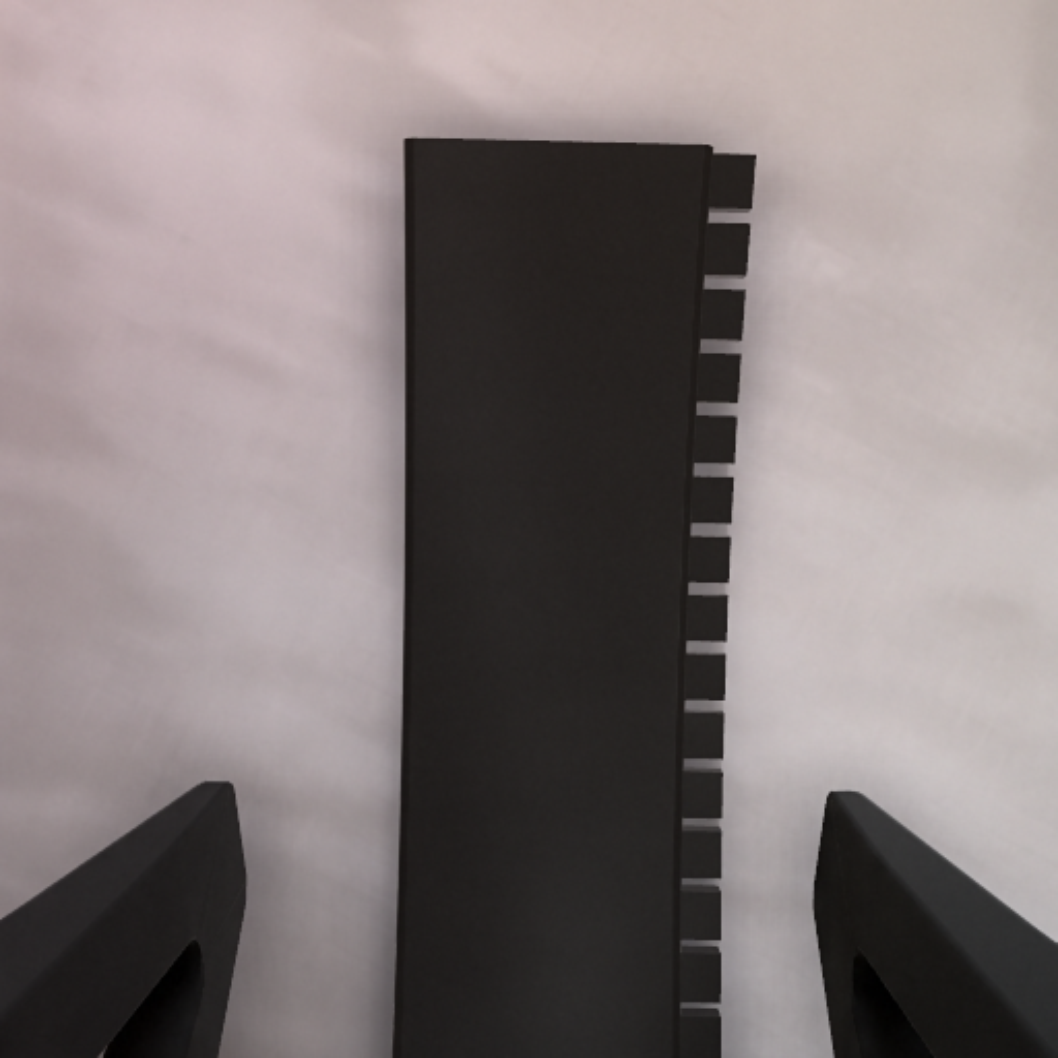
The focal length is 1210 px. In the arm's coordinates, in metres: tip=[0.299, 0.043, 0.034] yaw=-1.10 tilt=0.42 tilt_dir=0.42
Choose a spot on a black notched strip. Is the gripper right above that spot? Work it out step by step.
Black notched strip: pixel (521, 670)
Going straight down, the gripper lands at: (528, 810)
Offset right in the picture ≈ -0.001 m
Offset up in the picture ≈ 0.014 m
Picture right, in the arm's axes = (cos(yaw), sin(yaw)) = (cos(-1.10), sin(-1.10)) = (0.454, -0.891)
Picture up, in the arm's axes = (-sin(yaw), cos(yaw)) = (0.891, 0.454)
Move = offset right · picture right + offset up · picture up = -0.001 · (0.454, -0.891) + 0.014 · (0.891, 0.454) = (0.012, 0.007) m
Goal = tip + move = (0.299, 0.043) + (0.012, 0.007) = (0.311, 0.050) m
Distance to move = √(0.012² + 0.007²) = 0.014 m
Lined up (within 0.02 m)? 0.014 < 0.02, so yes
